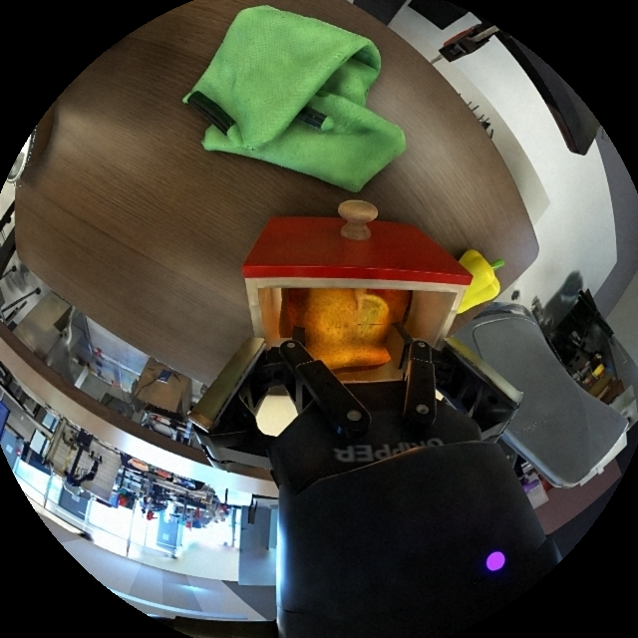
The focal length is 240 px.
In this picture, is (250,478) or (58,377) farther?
(250,478)

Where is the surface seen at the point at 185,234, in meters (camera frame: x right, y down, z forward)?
(-0.118, -0.075, 0.178)

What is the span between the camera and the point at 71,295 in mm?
200

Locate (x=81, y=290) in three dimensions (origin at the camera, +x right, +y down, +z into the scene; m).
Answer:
(-0.315, -0.038, 0.198)

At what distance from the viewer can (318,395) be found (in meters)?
0.08

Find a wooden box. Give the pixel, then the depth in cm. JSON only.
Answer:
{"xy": [437, 298], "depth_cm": 13.3}

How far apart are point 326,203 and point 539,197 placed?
1.36m

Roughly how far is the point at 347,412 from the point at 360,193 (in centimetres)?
16.0

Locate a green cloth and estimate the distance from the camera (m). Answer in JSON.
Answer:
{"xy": [278, 88], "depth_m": 0.087}

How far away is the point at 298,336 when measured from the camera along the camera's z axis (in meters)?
0.13

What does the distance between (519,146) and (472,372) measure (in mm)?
1253

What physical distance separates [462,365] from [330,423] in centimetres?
7.9

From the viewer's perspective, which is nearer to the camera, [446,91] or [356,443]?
[356,443]

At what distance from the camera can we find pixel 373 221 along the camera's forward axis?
166 millimetres

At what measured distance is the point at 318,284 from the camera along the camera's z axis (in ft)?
0.35

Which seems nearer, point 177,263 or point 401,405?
point 401,405

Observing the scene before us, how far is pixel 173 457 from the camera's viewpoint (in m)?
0.19

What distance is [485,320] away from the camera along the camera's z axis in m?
0.59

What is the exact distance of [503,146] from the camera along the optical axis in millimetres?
597
